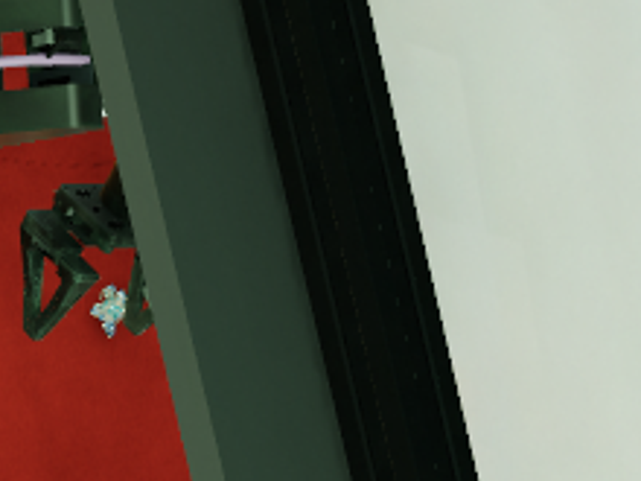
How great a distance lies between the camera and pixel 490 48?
9.832 feet

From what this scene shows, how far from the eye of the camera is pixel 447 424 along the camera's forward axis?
67.51 inches

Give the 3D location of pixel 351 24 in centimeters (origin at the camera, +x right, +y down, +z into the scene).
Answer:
(1.3, -9.4, 170.6)

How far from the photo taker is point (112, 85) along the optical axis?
1682 millimetres

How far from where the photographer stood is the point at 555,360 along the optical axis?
301.4 cm

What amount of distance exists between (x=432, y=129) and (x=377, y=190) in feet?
4.39

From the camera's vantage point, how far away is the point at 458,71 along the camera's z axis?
3.02 metres

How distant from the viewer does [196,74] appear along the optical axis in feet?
5.59

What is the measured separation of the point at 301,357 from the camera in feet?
5.67

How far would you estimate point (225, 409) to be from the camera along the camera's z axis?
5.541 ft

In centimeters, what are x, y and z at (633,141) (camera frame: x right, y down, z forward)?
(23.2, -7.4, 292.3)

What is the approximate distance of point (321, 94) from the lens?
5.545 ft

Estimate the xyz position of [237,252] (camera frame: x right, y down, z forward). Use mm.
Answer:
(-36, 5, 1707)
